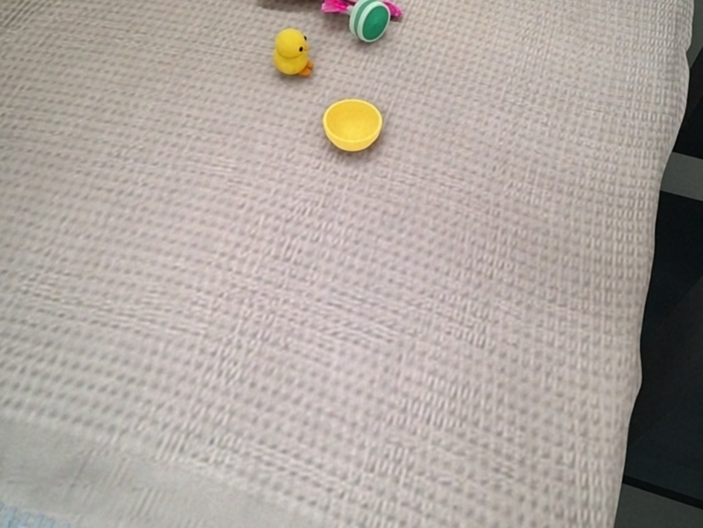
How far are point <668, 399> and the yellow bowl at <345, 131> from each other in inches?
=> 17.6 inches
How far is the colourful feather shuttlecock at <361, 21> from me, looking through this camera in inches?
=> 24.1 inches
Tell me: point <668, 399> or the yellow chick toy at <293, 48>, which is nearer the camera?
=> the yellow chick toy at <293, 48>
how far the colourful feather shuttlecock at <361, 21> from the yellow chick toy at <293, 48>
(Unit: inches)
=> 2.9 inches
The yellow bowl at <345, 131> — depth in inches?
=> 22.7 inches
